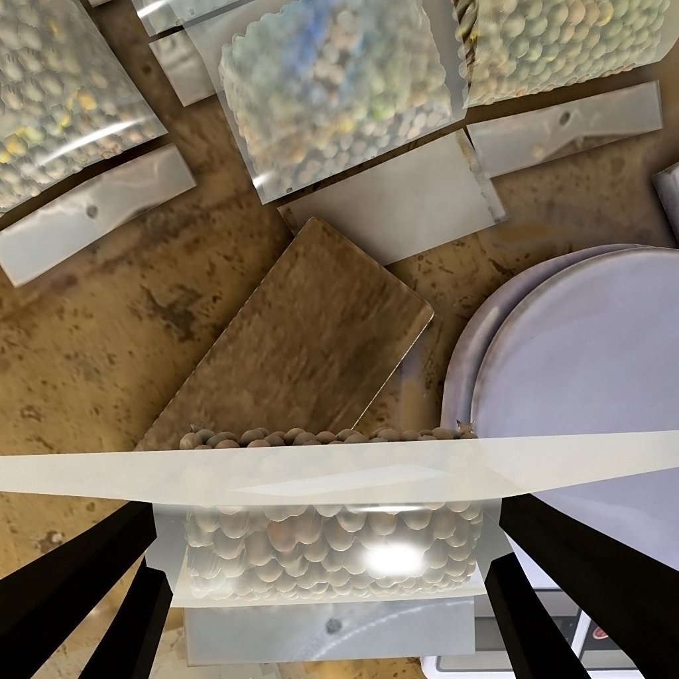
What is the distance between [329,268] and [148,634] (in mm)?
129

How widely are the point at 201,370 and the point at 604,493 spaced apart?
0.609 feet

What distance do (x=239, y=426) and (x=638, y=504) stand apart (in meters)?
0.181

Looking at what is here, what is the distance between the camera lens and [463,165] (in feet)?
0.549

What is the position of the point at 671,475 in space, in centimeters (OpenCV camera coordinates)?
(14.6, 6.0, 14.8)

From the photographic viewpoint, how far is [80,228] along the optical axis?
160 millimetres

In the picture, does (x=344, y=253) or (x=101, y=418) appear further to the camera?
(x=101, y=418)

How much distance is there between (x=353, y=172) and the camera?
16.7cm

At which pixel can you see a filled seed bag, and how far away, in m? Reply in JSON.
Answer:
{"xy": [416, 522], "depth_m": 0.080}

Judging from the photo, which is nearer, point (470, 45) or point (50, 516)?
point (470, 45)

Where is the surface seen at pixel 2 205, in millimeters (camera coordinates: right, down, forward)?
(-153, -61, 153)

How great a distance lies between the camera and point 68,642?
7.06 inches

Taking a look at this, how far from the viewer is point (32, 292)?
164 millimetres

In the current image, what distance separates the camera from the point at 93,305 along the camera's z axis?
0.545 feet

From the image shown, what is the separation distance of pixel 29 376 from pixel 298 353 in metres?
0.137

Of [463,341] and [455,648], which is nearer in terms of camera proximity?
[455,648]

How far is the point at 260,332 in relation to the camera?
0.151 meters

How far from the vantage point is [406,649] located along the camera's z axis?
0.387 ft
